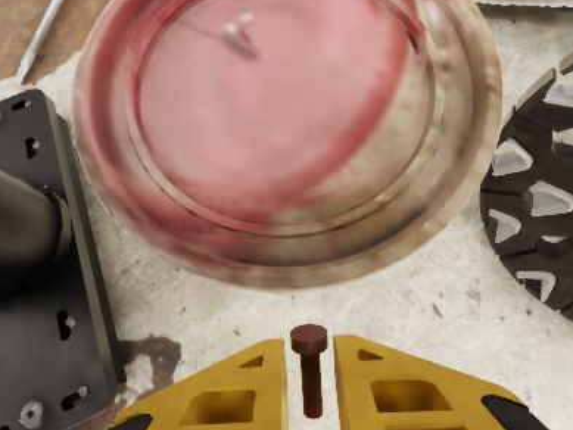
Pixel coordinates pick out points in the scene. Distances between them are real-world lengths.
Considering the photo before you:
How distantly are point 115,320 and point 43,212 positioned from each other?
73 mm

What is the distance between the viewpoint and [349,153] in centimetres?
13.5

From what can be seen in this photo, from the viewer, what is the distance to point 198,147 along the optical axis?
138 mm

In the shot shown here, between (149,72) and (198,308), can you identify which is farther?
(198,308)

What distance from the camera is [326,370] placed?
215mm

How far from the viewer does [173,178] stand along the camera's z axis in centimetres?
13.5

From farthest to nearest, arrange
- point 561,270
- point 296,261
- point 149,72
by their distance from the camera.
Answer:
point 561,270, point 149,72, point 296,261

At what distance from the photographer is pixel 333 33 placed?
0.486ft

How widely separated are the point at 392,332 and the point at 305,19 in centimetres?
16.3

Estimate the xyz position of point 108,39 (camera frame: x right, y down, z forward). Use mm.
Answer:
(-70, -69, 144)

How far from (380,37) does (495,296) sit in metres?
0.15

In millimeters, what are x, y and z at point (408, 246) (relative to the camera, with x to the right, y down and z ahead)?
(35, 8, 116)

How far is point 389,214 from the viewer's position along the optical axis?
12.7cm

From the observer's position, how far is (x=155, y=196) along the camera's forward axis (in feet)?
0.43

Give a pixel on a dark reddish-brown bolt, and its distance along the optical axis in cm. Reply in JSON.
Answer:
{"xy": [308, 351], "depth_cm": 8.6}

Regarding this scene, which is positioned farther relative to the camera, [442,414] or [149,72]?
[149,72]

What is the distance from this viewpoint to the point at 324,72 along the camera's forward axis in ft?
0.47

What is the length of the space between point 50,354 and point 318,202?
160mm
